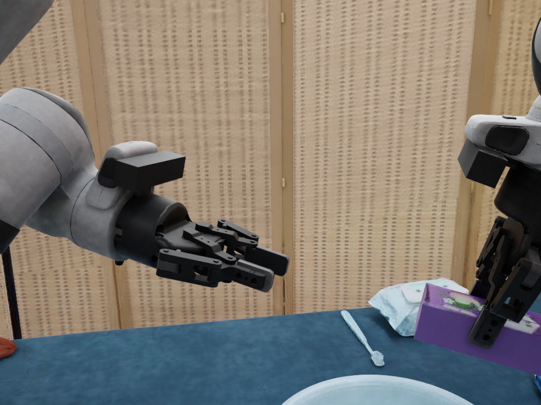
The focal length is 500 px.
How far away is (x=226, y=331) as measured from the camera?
89.7cm

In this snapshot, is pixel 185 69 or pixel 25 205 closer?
pixel 25 205

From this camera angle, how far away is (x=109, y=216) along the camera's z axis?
20.22 inches

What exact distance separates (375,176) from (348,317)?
1.739 ft

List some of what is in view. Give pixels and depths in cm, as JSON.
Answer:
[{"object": "toothbrush", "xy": [350, 321], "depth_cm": 90.7}, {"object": "black pole", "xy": [6, 254], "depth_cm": 133.3}]

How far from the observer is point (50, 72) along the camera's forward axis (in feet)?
4.52

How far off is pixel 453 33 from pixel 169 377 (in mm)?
988

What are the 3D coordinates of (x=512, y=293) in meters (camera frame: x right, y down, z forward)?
(0.204, 0.077, 0.419)

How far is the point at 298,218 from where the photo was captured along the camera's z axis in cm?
146.8

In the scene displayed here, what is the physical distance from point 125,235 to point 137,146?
0.307 feet

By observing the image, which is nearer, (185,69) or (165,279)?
(185,69)

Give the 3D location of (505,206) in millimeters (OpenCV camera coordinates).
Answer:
(209, 4, 443)

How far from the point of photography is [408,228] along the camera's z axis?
53.03 inches

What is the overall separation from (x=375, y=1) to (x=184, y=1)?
49.7 centimetres

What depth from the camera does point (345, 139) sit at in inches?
53.42

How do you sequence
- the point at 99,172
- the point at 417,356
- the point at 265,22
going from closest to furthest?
the point at 99,172
the point at 417,356
the point at 265,22

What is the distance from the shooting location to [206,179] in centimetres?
146.1

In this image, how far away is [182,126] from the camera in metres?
1.42
